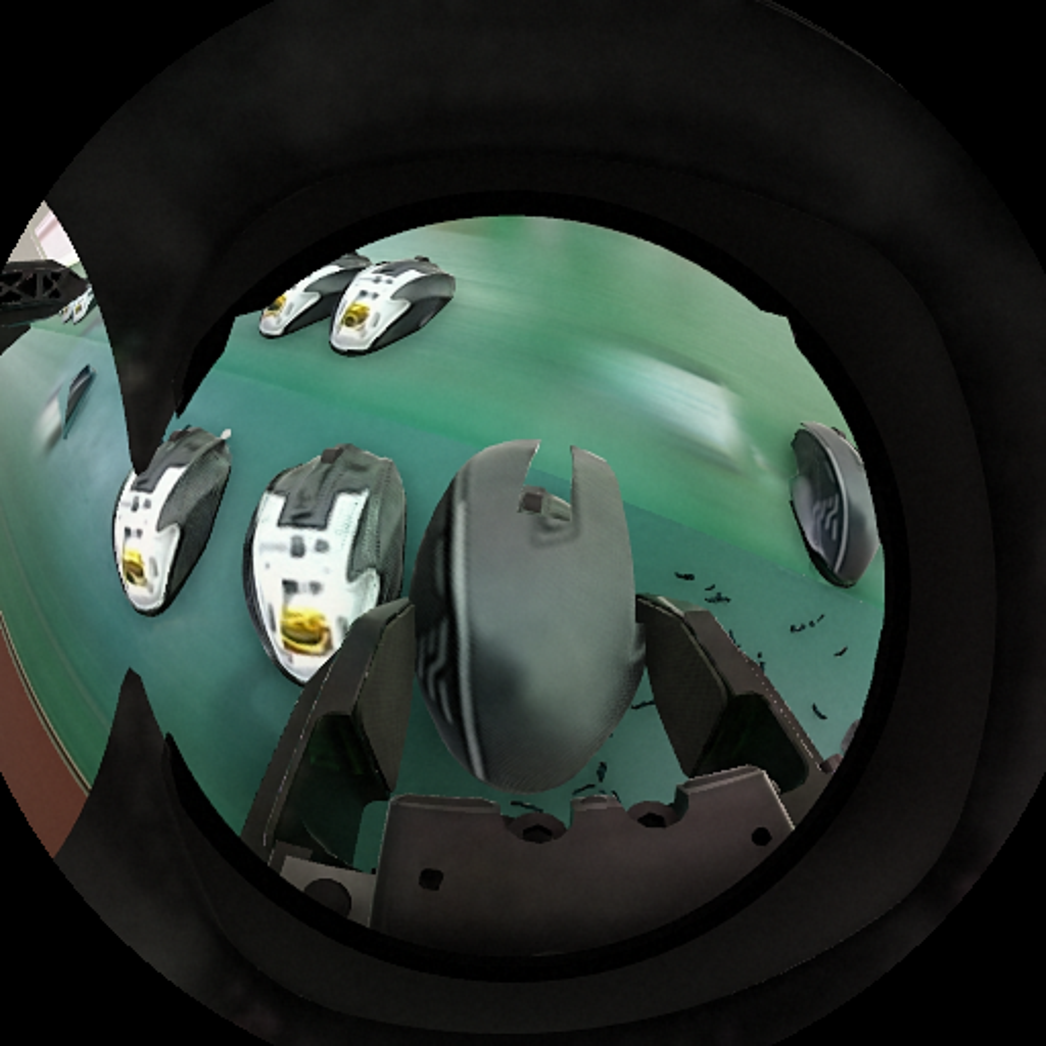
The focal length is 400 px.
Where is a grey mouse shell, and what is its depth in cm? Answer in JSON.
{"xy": [515, 636], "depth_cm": 8.8}
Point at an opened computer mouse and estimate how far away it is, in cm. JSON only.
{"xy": [168, 513], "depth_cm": 14.9}
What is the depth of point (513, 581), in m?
0.09
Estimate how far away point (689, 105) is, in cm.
1.0
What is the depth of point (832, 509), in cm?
18.2
